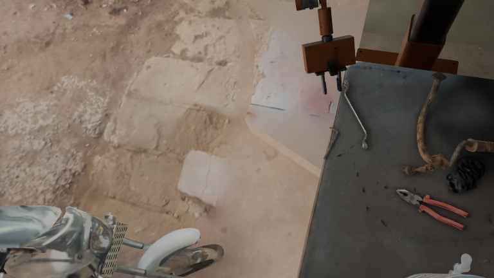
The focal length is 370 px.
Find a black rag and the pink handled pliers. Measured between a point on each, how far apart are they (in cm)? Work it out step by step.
Black rag: pixel (465, 166), depth ≈ 115.1 cm
Pink handled pliers: pixel (405, 195), depth ≈ 117.2 cm
Gap across the image ≈ 20.1 cm
Depth gap = 117.2 − 115.1 = 2.1 cm
Total distance = √(gap across the image² + depth gap²) = √(20.1² + 2.1²) = 20.2 cm
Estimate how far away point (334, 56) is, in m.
1.17
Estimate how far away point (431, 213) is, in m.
1.14
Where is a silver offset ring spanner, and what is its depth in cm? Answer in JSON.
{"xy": [346, 85], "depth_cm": 132.4}
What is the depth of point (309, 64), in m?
1.17
